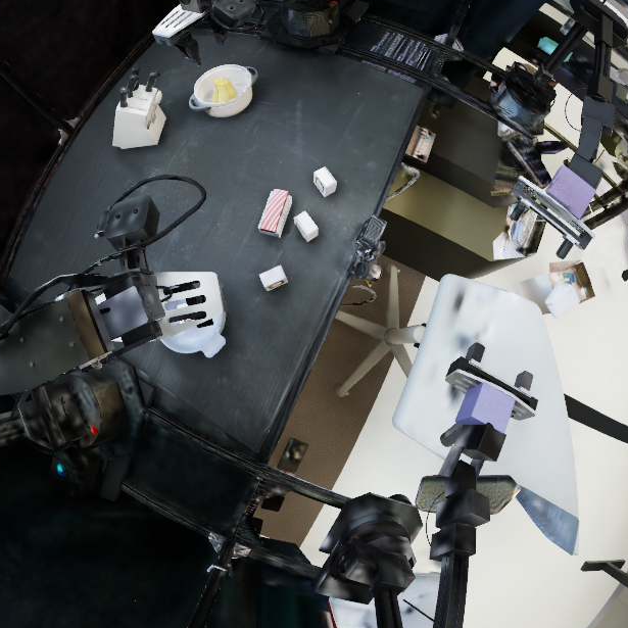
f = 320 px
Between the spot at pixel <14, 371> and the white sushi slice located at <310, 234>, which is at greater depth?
the white sushi slice located at <310, 234>
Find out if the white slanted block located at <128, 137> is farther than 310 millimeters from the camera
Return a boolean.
true
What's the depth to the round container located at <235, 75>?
approximately 537 millimeters
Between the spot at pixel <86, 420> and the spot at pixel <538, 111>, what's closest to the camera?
the spot at pixel <86, 420>
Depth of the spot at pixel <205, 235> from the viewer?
approximately 535 millimeters
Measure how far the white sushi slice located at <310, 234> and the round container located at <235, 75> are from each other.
approximately 406 millimeters
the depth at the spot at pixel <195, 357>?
approximately 516 millimeters
